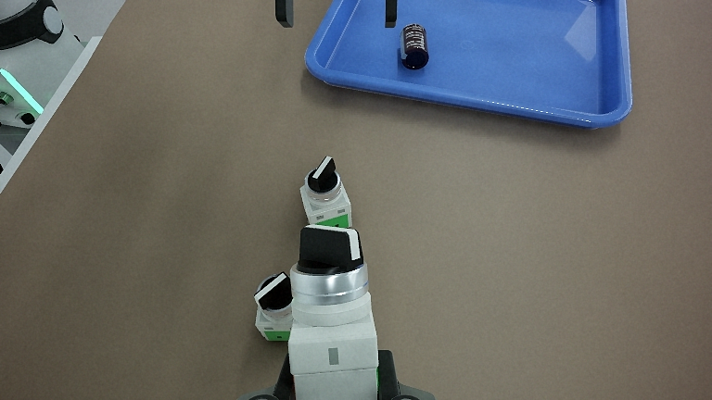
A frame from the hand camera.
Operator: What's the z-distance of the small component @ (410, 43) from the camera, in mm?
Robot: 494 mm
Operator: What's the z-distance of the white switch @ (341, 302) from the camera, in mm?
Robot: 158 mm
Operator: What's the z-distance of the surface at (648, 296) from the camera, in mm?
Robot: 357 mm
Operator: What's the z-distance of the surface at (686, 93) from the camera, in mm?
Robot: 481 mm
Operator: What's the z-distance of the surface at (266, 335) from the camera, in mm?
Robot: 336 mm
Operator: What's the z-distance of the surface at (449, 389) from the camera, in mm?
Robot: 324 mm
